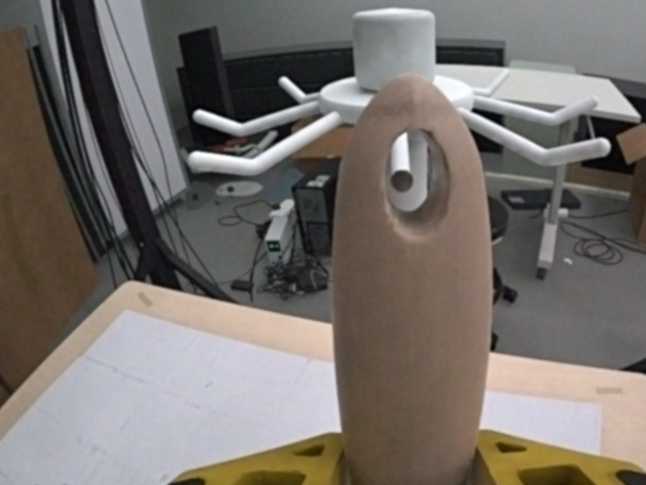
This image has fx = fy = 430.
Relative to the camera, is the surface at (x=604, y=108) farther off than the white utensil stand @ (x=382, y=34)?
Yep
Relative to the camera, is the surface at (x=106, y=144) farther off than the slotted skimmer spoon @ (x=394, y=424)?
Yep
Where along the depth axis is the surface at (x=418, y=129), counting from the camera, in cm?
5.1 centimeters
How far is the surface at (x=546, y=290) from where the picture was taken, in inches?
62.1 inches
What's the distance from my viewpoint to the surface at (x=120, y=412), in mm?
544 millimeters
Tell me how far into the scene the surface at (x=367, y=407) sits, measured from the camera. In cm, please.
6.1 centimeters
